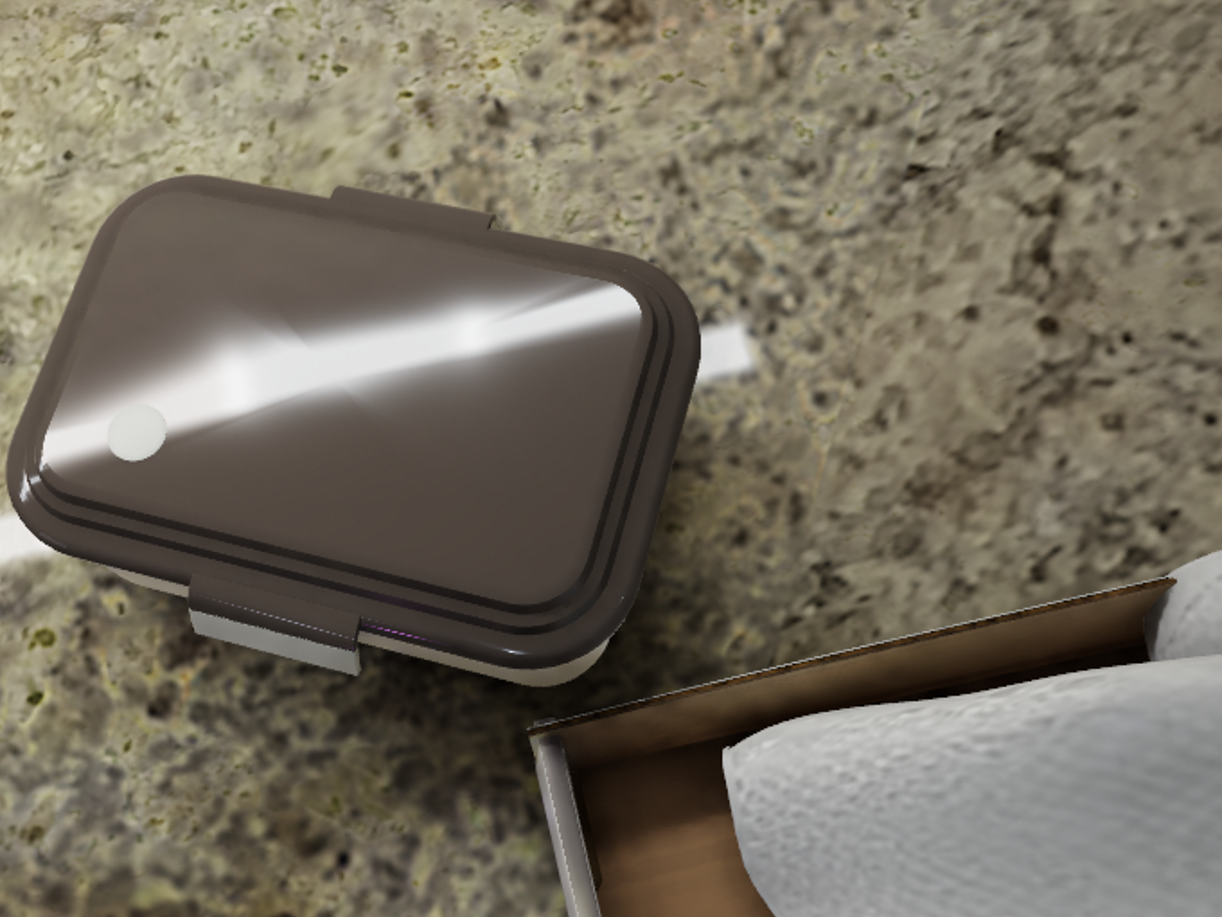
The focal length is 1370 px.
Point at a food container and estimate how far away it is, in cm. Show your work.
Location: (318, 425)
Edge pixels: (50, 343), (661, 509)
Span in the image = √((661 − 50)² + (509 − 343)²) = 633 px
Physical span ≈ 18.1 cm
Distance from the camera = focal length × physical span / span in the image = 1370 × 18.1 / 633 = 39.2 cm
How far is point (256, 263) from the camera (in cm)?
38.8
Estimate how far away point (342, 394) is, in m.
0.372
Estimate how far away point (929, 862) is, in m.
0.347
